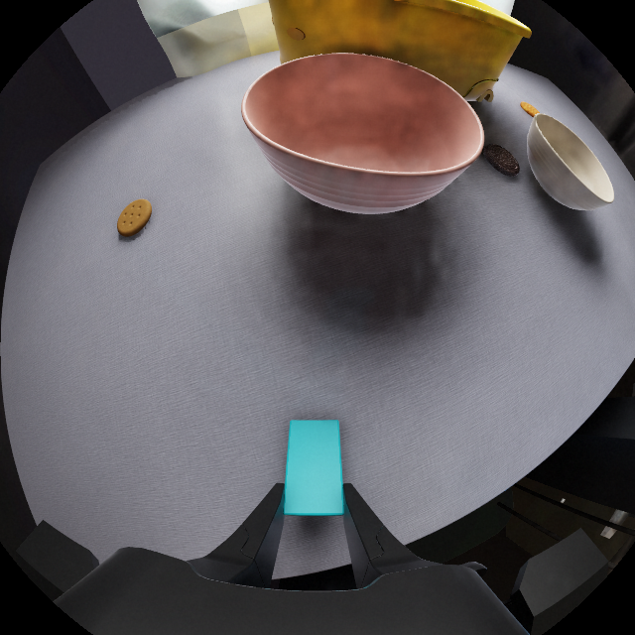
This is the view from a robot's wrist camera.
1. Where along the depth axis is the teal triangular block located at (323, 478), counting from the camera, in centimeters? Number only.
11.5
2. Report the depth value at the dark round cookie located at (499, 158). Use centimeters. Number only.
19.1
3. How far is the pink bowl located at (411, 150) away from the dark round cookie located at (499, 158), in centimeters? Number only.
11.0
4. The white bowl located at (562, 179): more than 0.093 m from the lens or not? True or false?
true
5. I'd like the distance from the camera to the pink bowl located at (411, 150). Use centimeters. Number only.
17.8
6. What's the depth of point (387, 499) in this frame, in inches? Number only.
5.4
